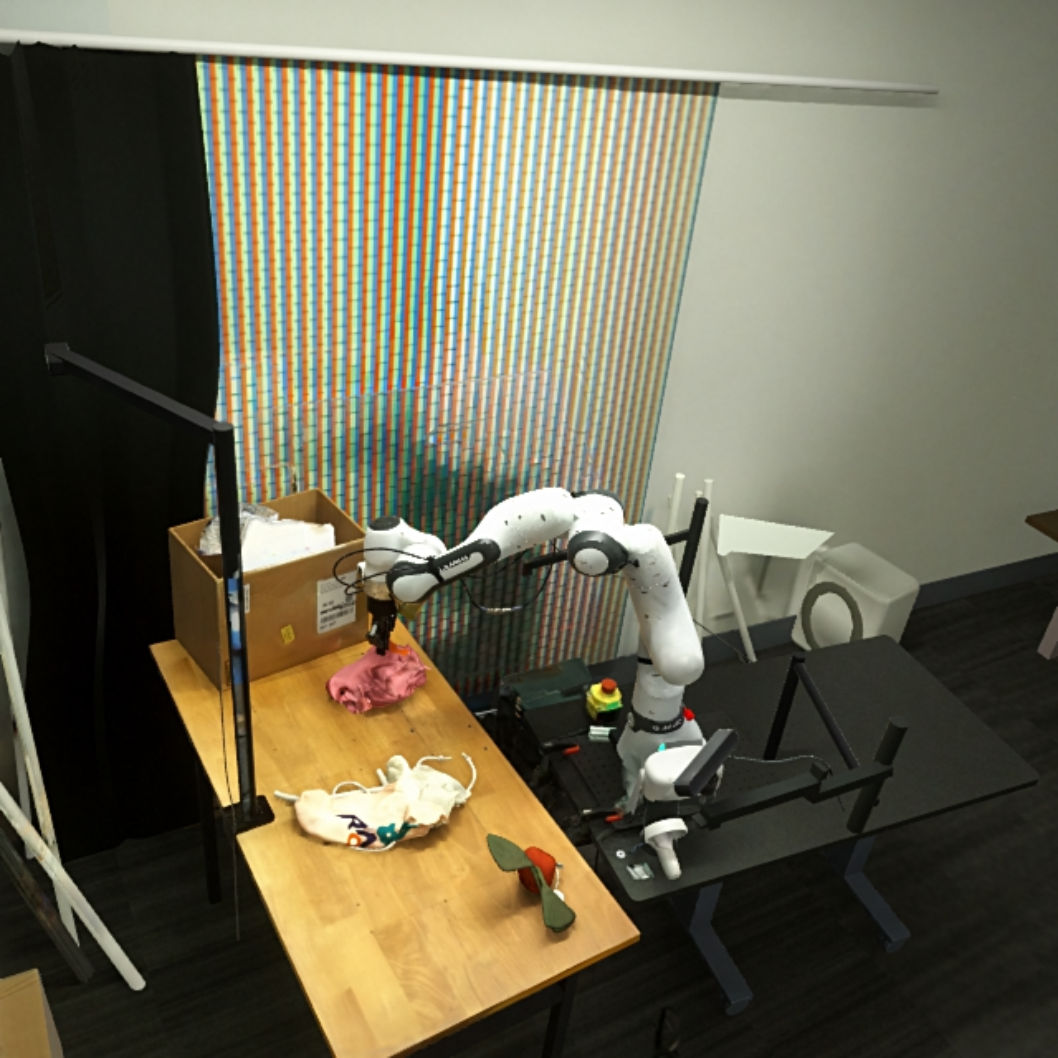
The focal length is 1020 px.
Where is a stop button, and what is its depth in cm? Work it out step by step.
Position in the image: (597, 708)
Opposite edges: (603, 681), (603, 723)
Apparent size = 723 - 681 = 42 px
Actual size: about 11.0 cm
Distance = focal length * actual size / apparent size = 1020 * 11.0 / 42 = 267.1 cm
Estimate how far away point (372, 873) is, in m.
1.968
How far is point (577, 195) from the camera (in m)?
2.746
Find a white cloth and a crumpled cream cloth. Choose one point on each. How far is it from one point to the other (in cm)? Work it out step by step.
White cloth: at (440, 791), depth: about 207.5 cm
Crumpled cream cloth: at (381, 817), depth: about 204.6 cm
Difference across the image: about 12.5 cm
Depth difference = 207.5 - 204.6 = 2.9 cm
Distance = sqrt(difference across the image^2 + depth difference^2) = sqrt(12.5^2 + 2.9^2) = 12.8 cm
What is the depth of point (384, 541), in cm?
217.6
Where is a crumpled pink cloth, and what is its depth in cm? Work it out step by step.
Position in the image: (400, 678)
Opposite edges: (344, 705), (416, 652)
Apparent size = sqrt((416 - 344)^2 + (705 - 652)^2) = 89 px
Actual size: about 20.7 cm
Distance = focal length * actual size / apparent size = 1020 * 20.7 / 89 = 237.2 cm
